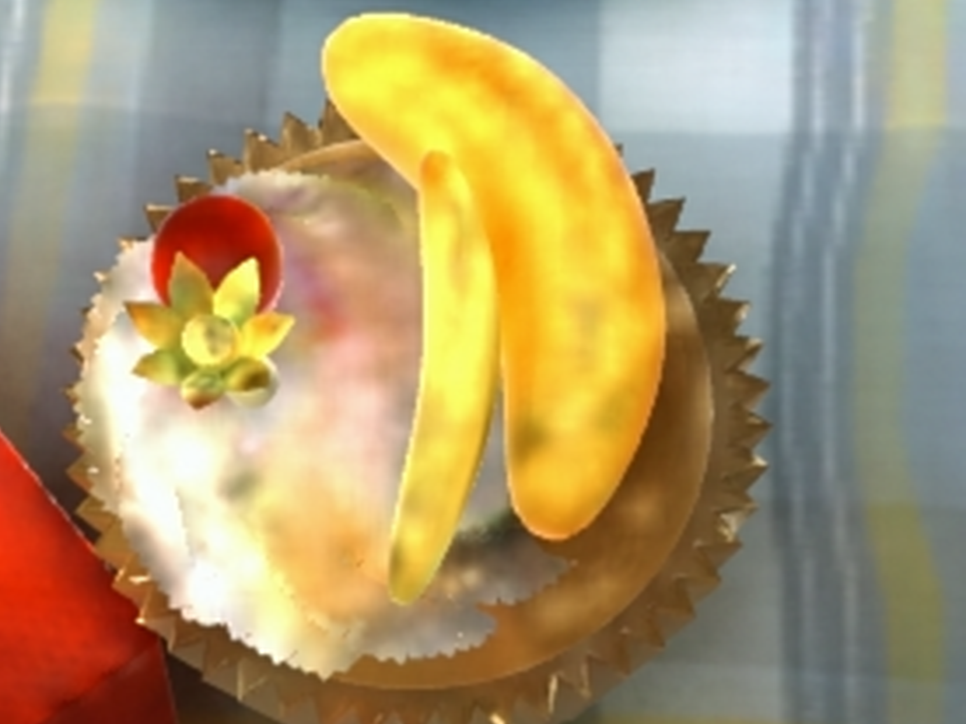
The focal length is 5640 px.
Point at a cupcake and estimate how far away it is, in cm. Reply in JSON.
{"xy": [407, 501], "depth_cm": 50.2}
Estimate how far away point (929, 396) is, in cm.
56.9
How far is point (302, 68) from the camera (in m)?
0.592
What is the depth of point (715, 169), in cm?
58.3
